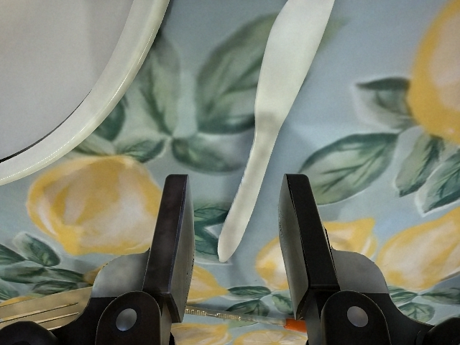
Okay so which is closer to the fingers, the thin white utensil or the spot at pixel (431, 187)?
=> the thin white utensil
Left or right of the gripper: the spot at pixel (289, 104)?
=> right
Compared with the jaws, is the spot at pixel (442, 41) on the left or the right?
=> right
